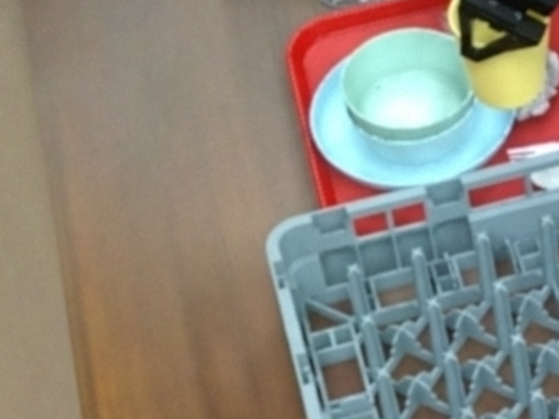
### Not the pixel distance, the real one: how far is the light green bowl @ (382,81) from pixel (490,415)?
approximately 0.38m

### What's the length of the vector from pixel (463,400) to pixel (358,69)?
approximately 0.36m

### How much distance separates the camera from the light green bowl @ (382,81)?
approximately 1.66m

### What's the depth of pixel (358,69) in this frame?
approximately 1.64m

### Which has the larger distance to the camera, pixel (463,400) or pixel (453,99)?
pixel (453,99)

### How big is the depth gap between pixel (261,195) and pixel (490,415)?
approximately 0.24m

### How far back from the lens is pixel (180,59)?
approximately 1.78m

### How far does pixel (412,212) lie from the point of view of this shot?
approximately 1.60m

